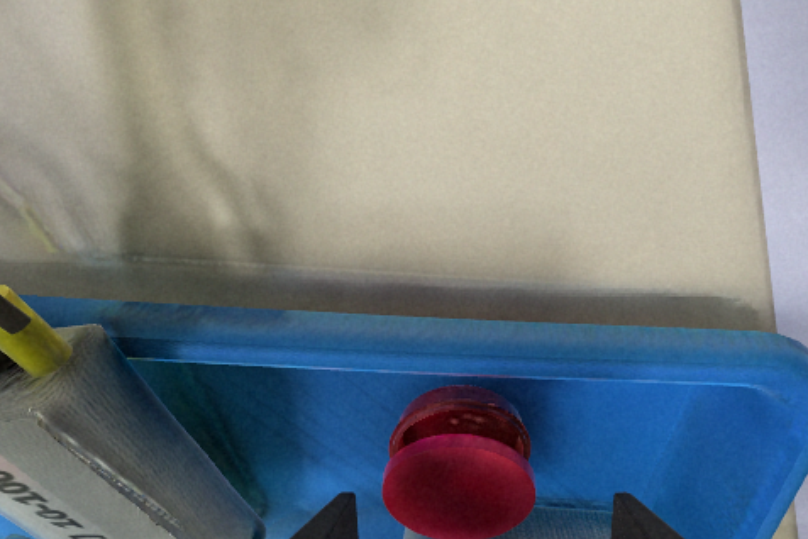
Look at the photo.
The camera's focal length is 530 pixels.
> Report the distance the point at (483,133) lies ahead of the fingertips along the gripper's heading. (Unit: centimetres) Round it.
roughly 2 cm
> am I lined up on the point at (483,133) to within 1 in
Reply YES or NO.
NO
